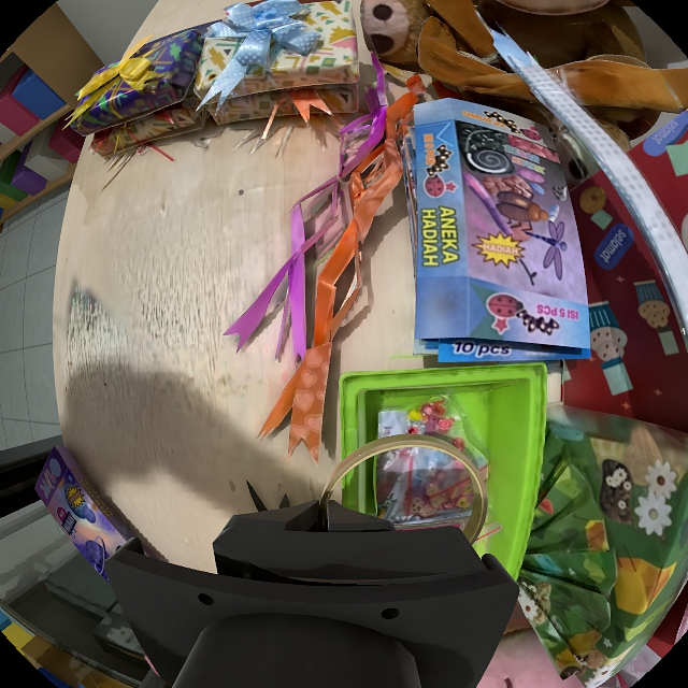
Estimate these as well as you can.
How far is the long white strip located at [617, 165] from where the picture was taken? A rough figure will do.
Answer:
Approx. 11 cm
How far is the purple ribbon strips located at [249, 316] from where the picture was taken? A rough figure will do.
Answer:
Approx. 23 cm
How far is the flat folded carton located at [467, 153] from where the picture was taken? A rough figure will do.
Answer:
Approx. 18 cm
How far is the orange ribbon strips located at [309, 380] from where the picture was taken? A rough figure will do.
Answer:
Approx. 22 cm
How far is the tape roll located at [368, 448] from where the picture was taken? A rough figure will do.
Answer:
Approx. 14 cm
How far is the spot at pixel [524, 314] from where the picture was taken? A rough figure will do.
Answer:
Approx. 17 cm
If I drew a straight line from the purple ribbon strips located at [249, 316] to the spot at pixel [25, 342], how long would it be? A rough figure will do.
Answer:
Approx. 184 cm
